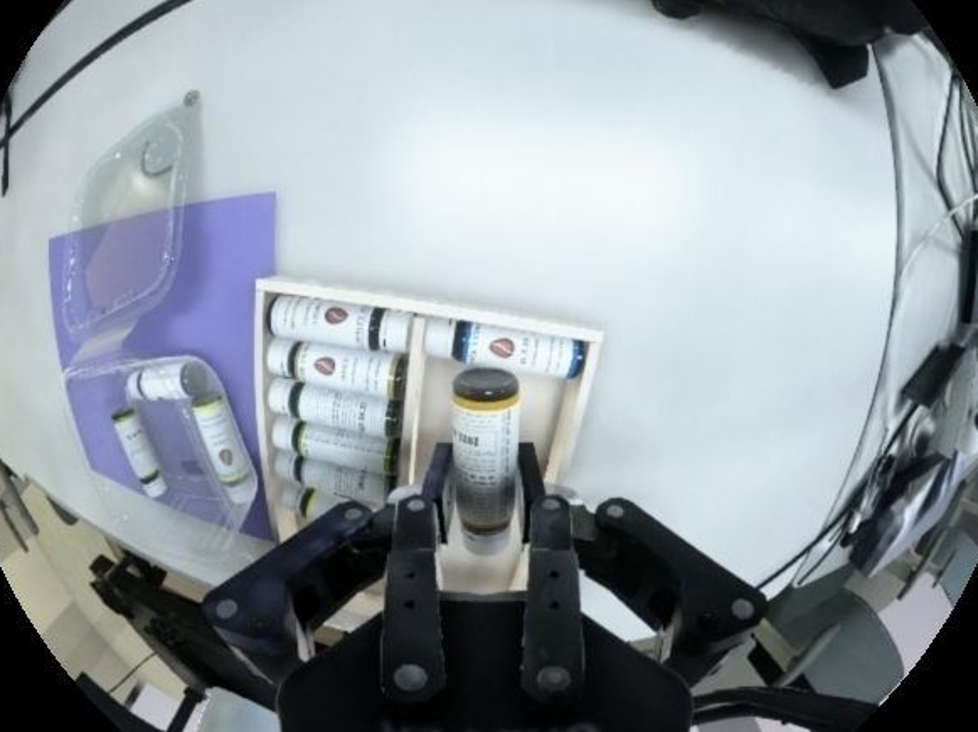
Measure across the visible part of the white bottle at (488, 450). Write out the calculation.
True span ≈ 2.3 cm
Endpoints: (453, 450), (518, 450)
Span in pixels = 518 − 453 = 65 px
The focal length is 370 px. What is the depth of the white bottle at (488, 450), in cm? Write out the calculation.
Depth = focal length × true span ÷ span in pixels = 370 × 2.3 ÷ 65 = 13.1 cm
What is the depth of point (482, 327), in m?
0.18
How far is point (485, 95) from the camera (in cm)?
17.2
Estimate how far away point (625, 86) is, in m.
0.17
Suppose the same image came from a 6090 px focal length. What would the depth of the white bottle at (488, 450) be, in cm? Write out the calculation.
Depth = focal length × true span ÷ span in pixels = 6090 × 2.3 ÷ 65 = 215.5 cm
